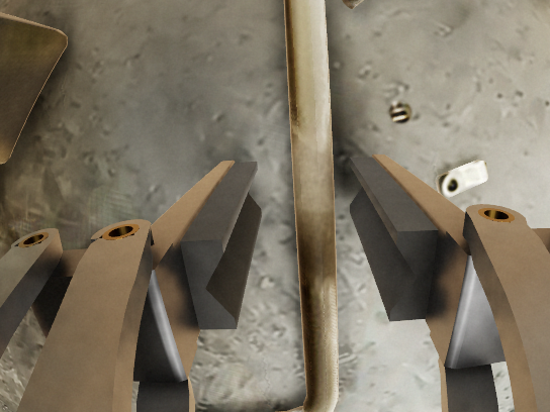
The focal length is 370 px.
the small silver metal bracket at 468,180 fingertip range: 0.06 metres
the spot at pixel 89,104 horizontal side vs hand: left
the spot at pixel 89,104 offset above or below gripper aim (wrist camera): up by 0.03 metres
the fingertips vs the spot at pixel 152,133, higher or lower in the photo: lower
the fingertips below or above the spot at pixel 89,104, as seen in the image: below
